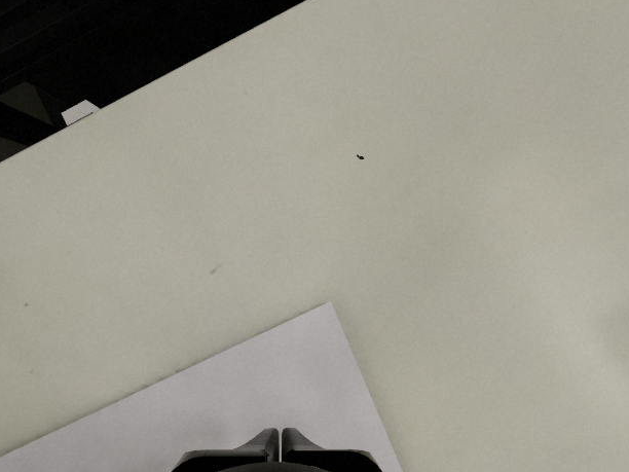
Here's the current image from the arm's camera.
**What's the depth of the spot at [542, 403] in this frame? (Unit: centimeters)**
18.1 centimeters

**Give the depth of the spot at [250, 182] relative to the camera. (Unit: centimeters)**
18.1 centimeters

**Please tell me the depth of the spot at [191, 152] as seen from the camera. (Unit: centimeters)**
18.1 centimeters

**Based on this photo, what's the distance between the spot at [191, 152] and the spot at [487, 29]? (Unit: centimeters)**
14.7 centimeters

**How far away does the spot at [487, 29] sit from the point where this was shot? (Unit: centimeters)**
18.4 centimeters

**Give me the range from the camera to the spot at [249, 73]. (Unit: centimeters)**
18.2 centimeters

